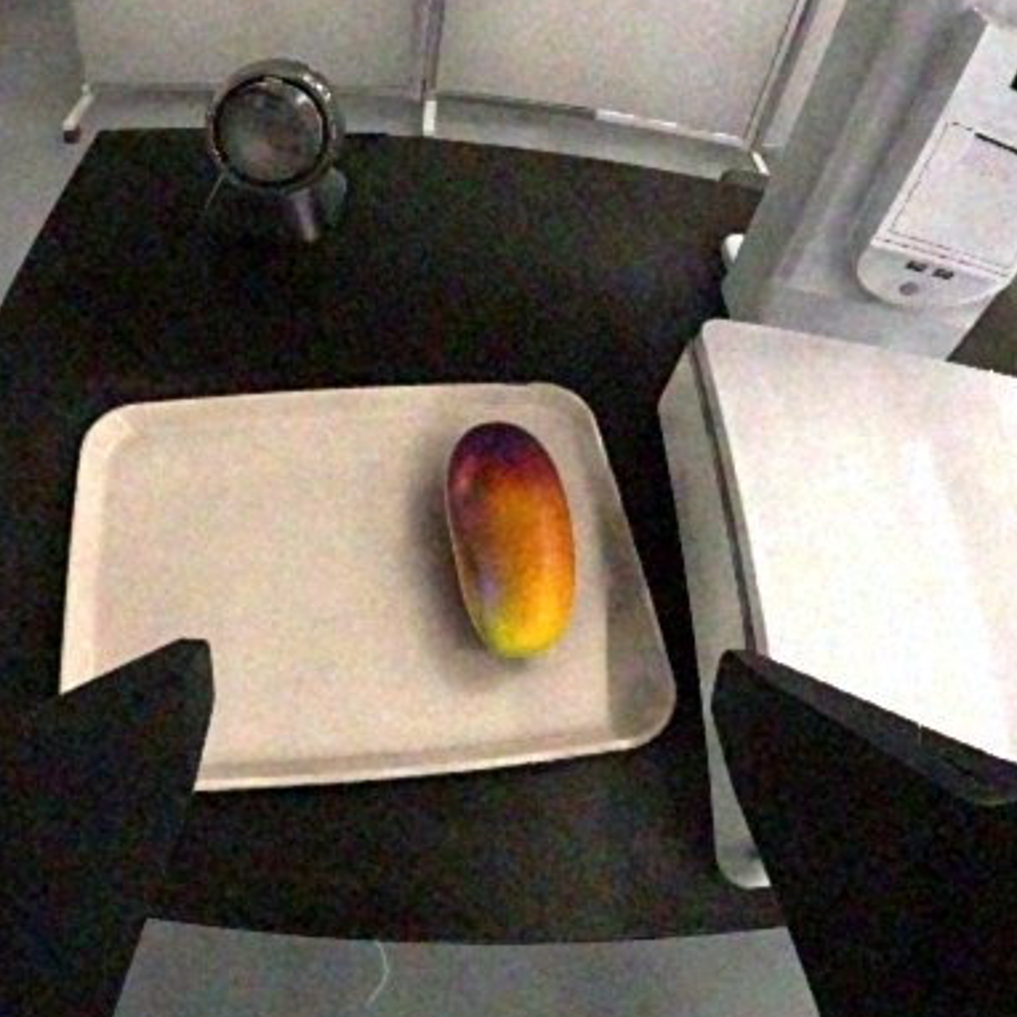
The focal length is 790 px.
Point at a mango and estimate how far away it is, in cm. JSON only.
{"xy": [533, 592], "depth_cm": 36.6}
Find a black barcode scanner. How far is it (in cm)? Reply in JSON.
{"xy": [275, 142], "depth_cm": 48.0}
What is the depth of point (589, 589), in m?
0.430
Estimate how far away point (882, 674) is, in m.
0.315
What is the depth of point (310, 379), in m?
0.494
